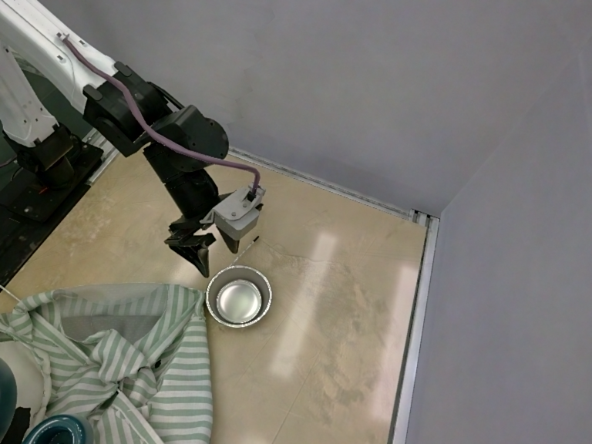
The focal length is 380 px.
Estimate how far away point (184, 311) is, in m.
0.660
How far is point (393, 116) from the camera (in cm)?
72.2
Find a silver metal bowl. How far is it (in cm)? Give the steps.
Position in the image: (233, 307)
Opposite edges: (205, 296), (272, 296)
Apparent span = 272 - 205 = 67 px
Physical span ~ 11.8 cm
Depth = focal length * physical span / apparent span = 380 * 11.8 / 67 = 66.9 cm
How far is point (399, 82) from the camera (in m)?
0.661
